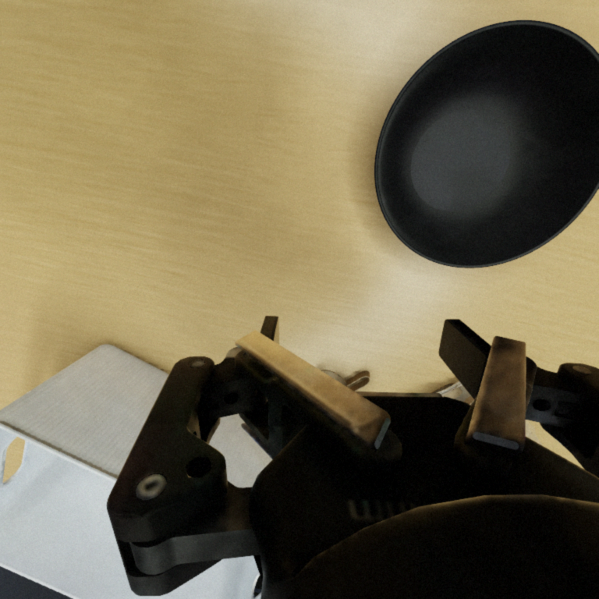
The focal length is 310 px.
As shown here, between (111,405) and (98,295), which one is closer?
(111,405)

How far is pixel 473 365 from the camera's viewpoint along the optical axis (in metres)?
0.130

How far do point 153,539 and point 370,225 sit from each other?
12.43 inches

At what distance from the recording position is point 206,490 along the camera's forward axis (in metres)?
0.066

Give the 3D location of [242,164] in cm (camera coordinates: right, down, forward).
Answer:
(-6.0, -14.2, 32.4)

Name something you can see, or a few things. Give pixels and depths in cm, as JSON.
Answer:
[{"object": "black bowl", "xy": [490, 142], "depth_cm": 28.4}]

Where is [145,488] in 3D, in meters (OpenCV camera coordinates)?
(-0.033, 0.040, 0.065)

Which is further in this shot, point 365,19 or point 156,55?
point 156,55

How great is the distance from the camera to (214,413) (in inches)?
4.41

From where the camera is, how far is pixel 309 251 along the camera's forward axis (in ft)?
1.152

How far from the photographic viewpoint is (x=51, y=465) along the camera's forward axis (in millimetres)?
509

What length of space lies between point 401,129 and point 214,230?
0.720 feet

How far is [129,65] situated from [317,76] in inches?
7.34

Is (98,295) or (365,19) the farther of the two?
(98,295)

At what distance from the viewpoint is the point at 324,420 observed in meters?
0.079

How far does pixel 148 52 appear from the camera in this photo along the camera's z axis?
29.6 cm

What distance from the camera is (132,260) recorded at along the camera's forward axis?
1.268 ft

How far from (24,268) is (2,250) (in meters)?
0.033
